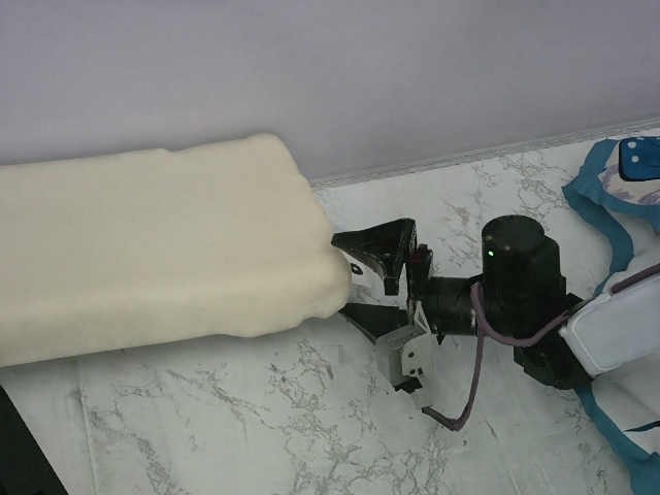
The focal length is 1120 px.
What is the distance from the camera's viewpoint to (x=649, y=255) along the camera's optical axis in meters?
1.191

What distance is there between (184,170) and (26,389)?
29.4cm

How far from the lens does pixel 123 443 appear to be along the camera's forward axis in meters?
1.096

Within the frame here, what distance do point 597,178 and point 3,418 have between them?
82.8 cm

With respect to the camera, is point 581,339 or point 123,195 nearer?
point 581,339

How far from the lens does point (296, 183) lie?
1.227 m

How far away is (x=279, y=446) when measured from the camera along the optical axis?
3.576 ft

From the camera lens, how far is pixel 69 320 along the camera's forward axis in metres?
1.062

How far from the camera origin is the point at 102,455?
108.8 centimetres

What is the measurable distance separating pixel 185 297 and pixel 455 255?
0.335 m

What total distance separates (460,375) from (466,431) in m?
0.068

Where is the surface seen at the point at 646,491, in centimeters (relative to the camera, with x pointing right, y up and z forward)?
(27.9, -21.5, 98.4)

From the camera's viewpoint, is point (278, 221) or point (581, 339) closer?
point (581, 339)

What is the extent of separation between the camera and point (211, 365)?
45.70 inches

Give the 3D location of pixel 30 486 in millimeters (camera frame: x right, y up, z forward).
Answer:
(-160, -128, 597)

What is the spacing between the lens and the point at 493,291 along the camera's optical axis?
3.396 feet

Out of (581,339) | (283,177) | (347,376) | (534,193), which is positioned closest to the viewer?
(581,339)
